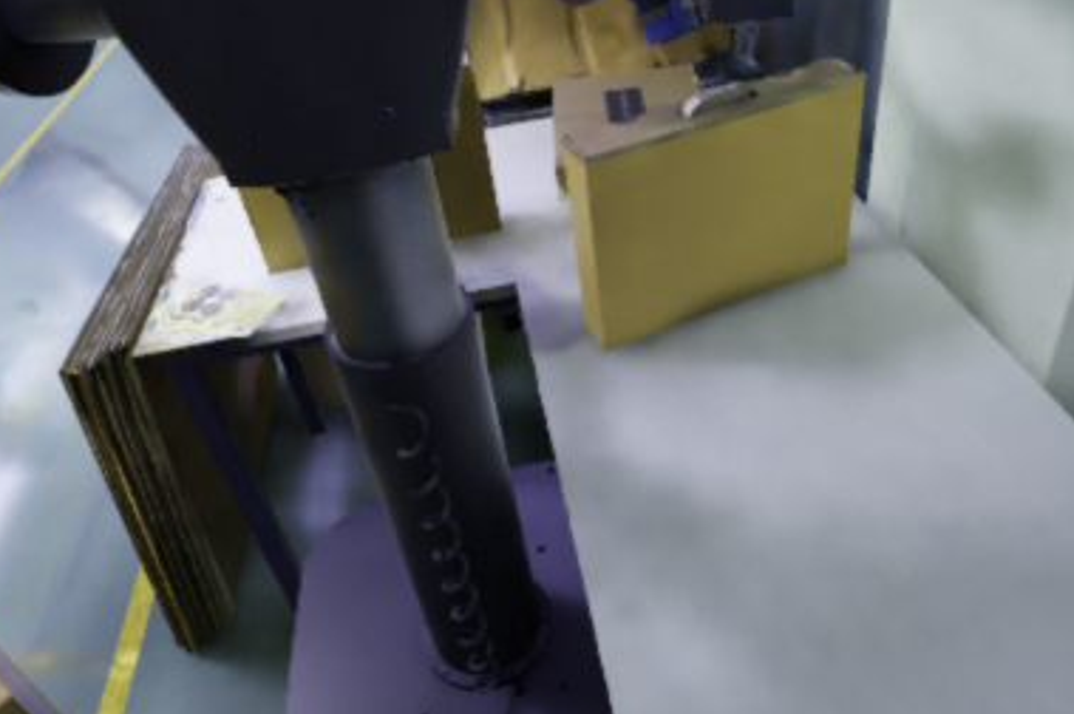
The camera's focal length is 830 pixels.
With the gripper opened to 0.6 ft, will the box located at column 775, row 219 fit between the fingers?
A: No
B: Yes
A
So how far is the flat carton located at column 89, row 395 from the box located at column 775, row 219?
A: 1.8 ft
B: 3.5 ft
C: 7.1 ft
B
